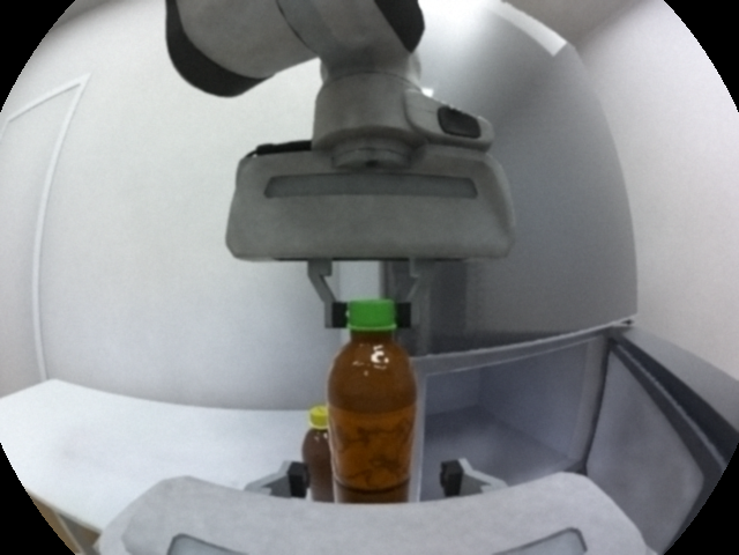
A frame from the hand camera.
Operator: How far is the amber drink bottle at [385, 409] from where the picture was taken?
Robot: around 149 millimetres
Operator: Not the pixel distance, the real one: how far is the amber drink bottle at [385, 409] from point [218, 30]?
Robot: around 252 millimetres
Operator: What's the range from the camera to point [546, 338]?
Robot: around 302 millimetres
